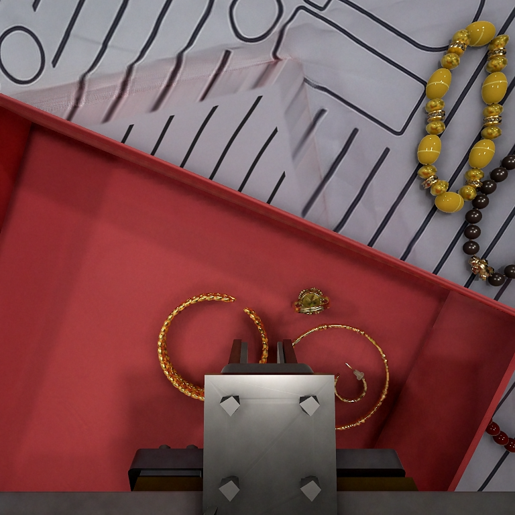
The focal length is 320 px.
TCP delta to the yellow oval bead bracelet @ column 440, row 84:
Right: 87 mm / up: 129 mm / forward: 35 mm
the thin gold bangle approach depth from the jaw tips:
7 mm
the gold ring @ column 308, row 300 axial distance ahead of gripper:
13 mm
